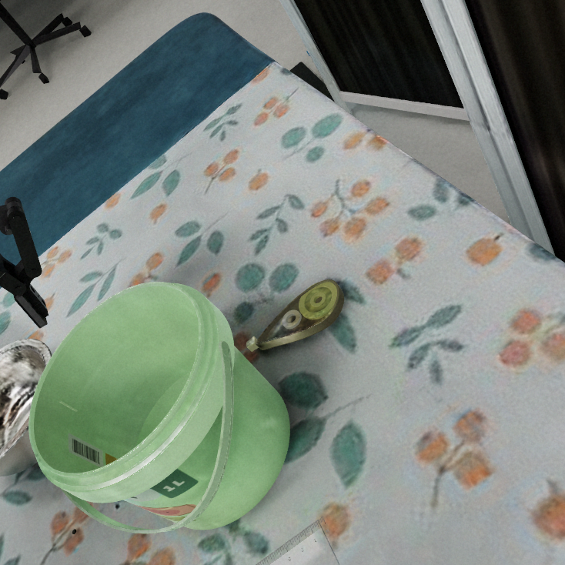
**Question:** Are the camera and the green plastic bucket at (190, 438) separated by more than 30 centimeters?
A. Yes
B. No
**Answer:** A

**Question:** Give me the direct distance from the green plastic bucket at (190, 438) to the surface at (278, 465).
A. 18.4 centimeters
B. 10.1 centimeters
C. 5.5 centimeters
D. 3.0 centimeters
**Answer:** B

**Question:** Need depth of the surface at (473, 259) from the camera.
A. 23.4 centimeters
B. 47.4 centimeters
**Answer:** B

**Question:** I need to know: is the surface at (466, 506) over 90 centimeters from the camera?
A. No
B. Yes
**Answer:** A

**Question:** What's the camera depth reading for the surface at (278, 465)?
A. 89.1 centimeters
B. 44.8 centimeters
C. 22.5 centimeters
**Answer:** B

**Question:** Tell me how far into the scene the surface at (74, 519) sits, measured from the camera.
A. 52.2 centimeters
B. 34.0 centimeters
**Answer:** A

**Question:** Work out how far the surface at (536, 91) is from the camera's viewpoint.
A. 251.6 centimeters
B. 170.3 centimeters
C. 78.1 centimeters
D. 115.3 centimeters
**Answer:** C

